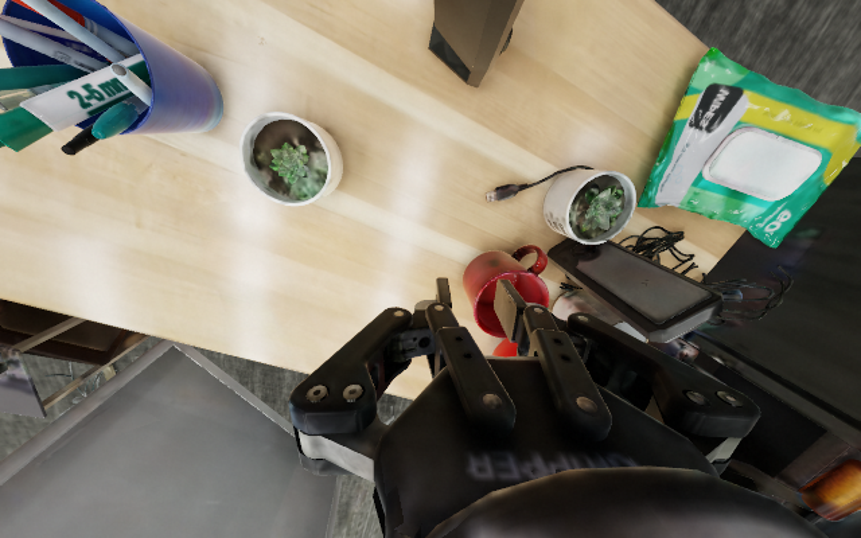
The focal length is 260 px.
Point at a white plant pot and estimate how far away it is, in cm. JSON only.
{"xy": [312, 166], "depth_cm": 25.9}
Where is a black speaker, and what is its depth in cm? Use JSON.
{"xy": [638, 281], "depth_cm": 25.1}
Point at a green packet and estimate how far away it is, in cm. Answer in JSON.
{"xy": [774, 160], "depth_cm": 30.1}
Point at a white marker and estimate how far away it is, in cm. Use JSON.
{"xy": [47, 108], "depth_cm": 16.3}
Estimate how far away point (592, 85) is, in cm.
28.8
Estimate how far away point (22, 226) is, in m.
0.28
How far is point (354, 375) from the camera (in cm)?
7.9
